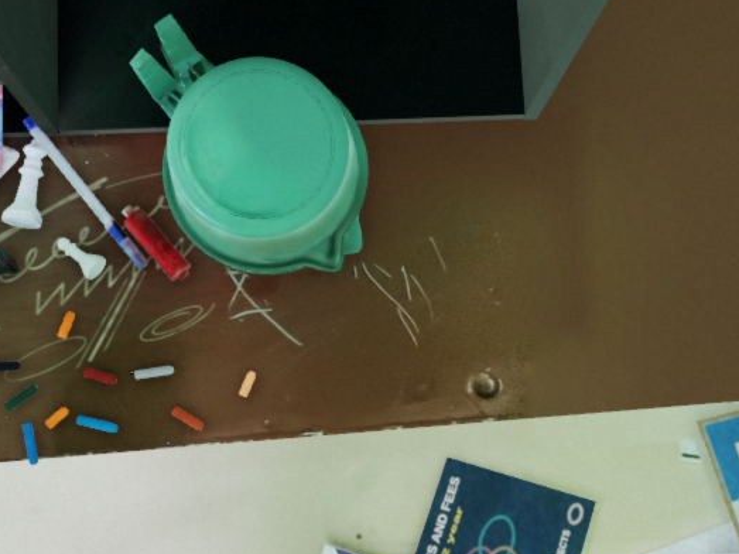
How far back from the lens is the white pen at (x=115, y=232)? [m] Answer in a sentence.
The white pen at (x=115, y=232) sits 0.966 metres from the camera.
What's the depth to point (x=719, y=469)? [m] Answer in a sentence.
In camera coordinates, point (x=719, y=469) has a depth of 1.977 metres.
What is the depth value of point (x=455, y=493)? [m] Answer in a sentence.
The range from the camera to point (x=455, y=493) is 1.989 metres.
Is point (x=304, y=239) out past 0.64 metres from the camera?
yes
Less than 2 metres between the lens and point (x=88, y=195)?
yes
